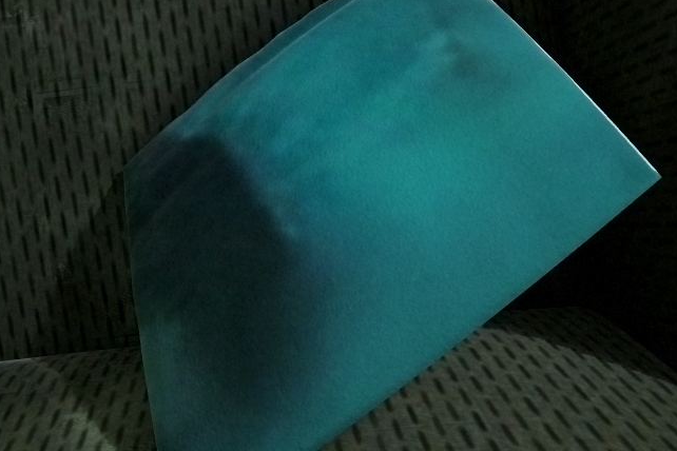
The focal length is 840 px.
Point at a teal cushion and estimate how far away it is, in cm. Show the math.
Location: (370, 162)
Edges: (143, 368), (542, 48)
Size in pixels = √((542 - 143)² + (368 - 48)²) = 511 px
Real size ≈ 24.0 cm
Depth = focal length × real size / size in pixels = 840 × 24.0 / 511 = 39.5 cm
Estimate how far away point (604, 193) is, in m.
0.336
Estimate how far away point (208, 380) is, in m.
0.349
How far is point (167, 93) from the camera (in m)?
0.536
